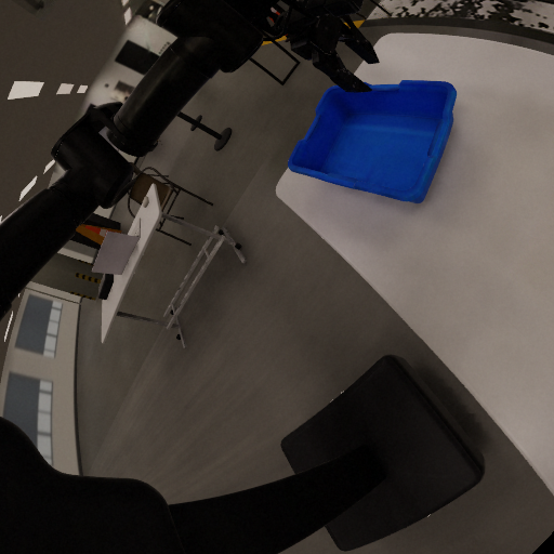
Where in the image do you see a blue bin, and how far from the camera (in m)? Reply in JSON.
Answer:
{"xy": [381, 155], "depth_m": 0.484}

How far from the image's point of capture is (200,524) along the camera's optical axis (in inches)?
11.77

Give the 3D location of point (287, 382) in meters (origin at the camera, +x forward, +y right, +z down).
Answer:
(1.460, 0.063, 0.582)

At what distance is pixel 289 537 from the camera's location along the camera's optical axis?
35.7cm

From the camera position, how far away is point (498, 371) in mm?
270

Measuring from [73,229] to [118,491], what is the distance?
0.317 meters

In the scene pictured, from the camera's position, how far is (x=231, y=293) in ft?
6.697

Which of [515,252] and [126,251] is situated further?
[126,251]

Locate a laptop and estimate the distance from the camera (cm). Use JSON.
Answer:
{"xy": [111, 250], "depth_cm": 156.8}

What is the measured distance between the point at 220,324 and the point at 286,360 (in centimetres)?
72.6

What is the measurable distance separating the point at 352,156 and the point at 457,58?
34.8 cm

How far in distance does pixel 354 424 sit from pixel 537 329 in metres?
0.745

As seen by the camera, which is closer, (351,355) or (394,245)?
(394,245)

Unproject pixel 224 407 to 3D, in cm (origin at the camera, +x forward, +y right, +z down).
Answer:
(176.2, -34.9, 91.0)

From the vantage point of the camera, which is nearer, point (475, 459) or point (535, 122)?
point (535, 122)

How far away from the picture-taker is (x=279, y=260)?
5.769 feet

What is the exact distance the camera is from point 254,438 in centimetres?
149.6

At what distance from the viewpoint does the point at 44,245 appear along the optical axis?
0.249 meters

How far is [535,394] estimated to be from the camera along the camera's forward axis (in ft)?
0.728
